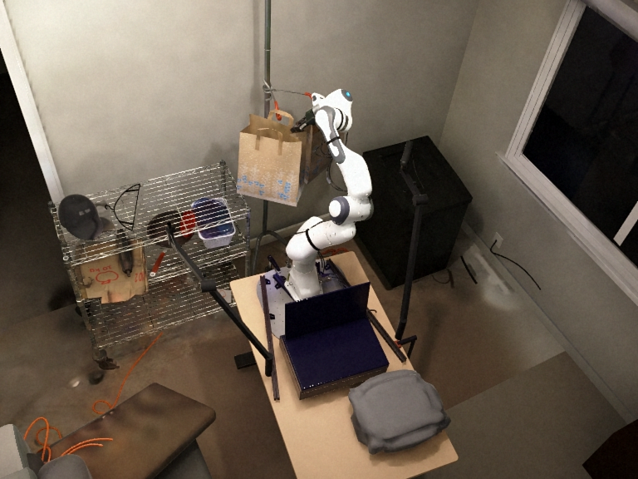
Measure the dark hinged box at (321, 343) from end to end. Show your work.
Actual size ≈ 43.5 cm
Edges: (282, 354), (373, 330)
Size in the image = √((373 - 282)² + (354 - 330)²) = 94 px
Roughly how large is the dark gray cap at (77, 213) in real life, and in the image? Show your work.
Actual size ≈ 23.2 cm
Edges: (63, 199), (98, 235)
Size in the image = √((98 - 63)² + (235 - 199)²) = 50 px
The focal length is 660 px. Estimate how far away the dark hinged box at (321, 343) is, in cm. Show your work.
Distance from the camera = focal length · actual size / size in the image = 660 · 43.5 / 94 = 305.4 cm
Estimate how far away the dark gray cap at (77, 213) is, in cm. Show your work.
Distance from the camera = focal length · actual size / size in the image = 660 · 23.2 / 50 = 306.2 cm
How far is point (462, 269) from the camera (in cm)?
447.1
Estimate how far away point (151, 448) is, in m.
2.875
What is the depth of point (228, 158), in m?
3.754
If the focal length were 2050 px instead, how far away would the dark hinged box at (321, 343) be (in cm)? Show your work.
Distance from the camera = focal length · actual size / size in the image = 2050 · 43.5 / 94 = 948.7 cm
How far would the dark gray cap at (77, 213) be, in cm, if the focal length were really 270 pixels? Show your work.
Distance from the camera = focal length · actual size / size in the image = 270 · 23.2 / 50 = 125.3 cm
